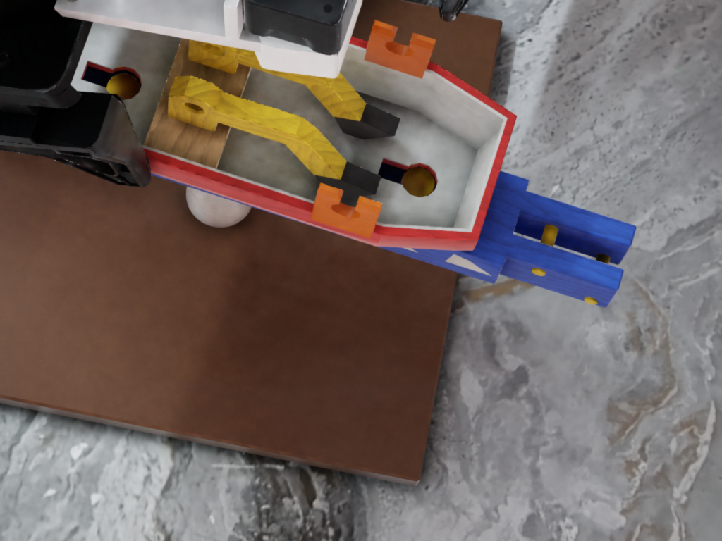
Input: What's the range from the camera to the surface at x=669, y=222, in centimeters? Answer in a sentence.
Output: The surface at x=669, y=222 is at a depth of 111.9 cm.
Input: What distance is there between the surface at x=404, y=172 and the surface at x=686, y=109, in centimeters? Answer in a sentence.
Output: The direct distance between the surface at x=404, y=172 and the surface at x=686, y=109 works out to 16.0 cm.
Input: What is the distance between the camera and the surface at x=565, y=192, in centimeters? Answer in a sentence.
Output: The distance between the camera and the surface at x=565, y=192 comes out to 111.8 cm.
